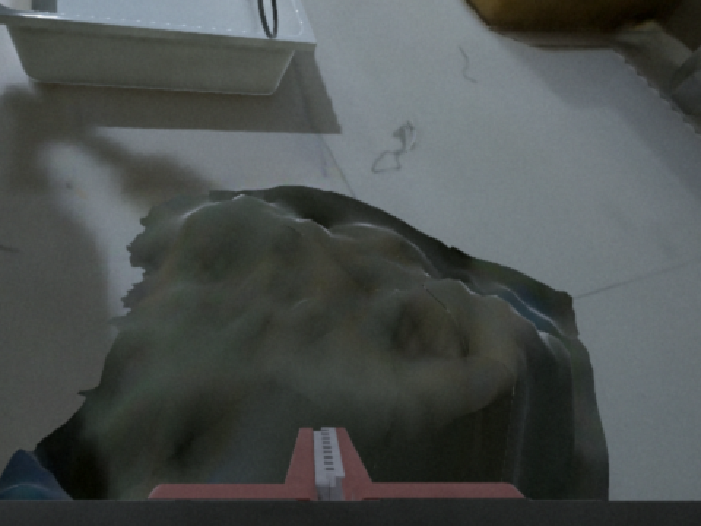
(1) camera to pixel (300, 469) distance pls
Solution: 117 mm
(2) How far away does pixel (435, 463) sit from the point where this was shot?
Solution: 258 mm
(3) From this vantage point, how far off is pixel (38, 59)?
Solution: 466 mm
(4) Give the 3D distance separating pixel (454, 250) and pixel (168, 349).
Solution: 269 mm
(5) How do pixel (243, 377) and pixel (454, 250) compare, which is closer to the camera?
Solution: pixel (243, 377)
